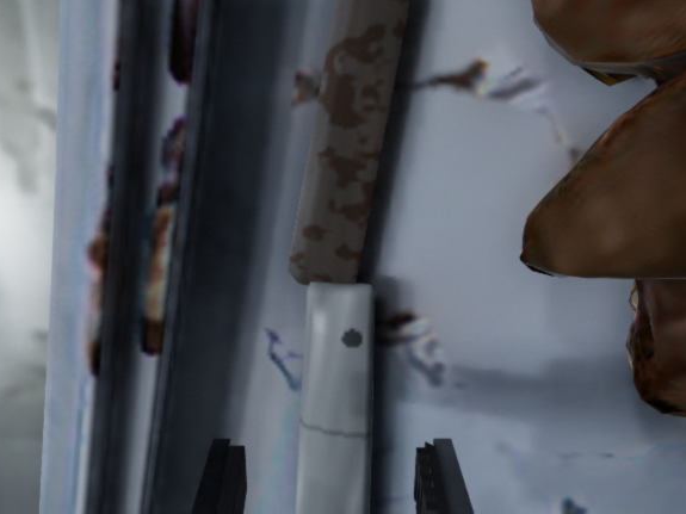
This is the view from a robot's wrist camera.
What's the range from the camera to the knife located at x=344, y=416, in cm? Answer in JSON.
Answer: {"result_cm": 19.3}
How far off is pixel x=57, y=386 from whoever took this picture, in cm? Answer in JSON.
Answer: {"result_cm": 16.3}
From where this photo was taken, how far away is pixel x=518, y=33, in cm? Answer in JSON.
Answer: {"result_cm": 16.8}
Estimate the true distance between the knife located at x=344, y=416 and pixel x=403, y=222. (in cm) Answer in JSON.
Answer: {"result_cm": 5.1}
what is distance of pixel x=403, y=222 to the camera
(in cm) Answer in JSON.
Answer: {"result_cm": 18.5}
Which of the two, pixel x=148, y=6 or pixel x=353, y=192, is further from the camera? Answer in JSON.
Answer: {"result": "pixel x=353, y=192"}
